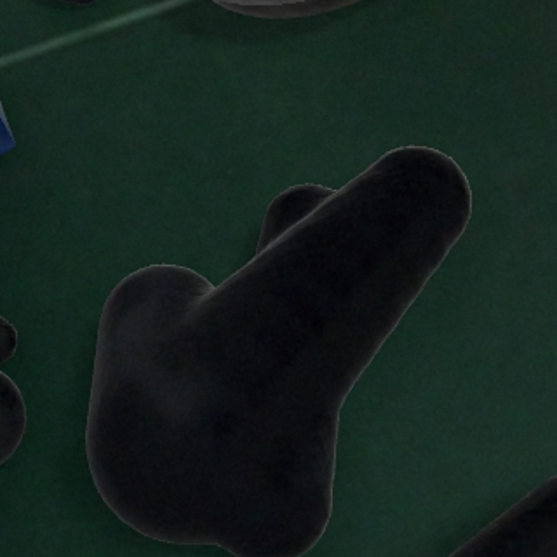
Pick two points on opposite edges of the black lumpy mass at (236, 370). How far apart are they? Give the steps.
Real size ≈ 16.9 cm
Edges: (158, 539), (322, 186)
Size in pixels = √((322 − 158)² + (539 − 186)²) = 389 px
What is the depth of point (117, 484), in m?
0.36
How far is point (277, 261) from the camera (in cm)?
39.1
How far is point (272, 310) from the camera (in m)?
0.38
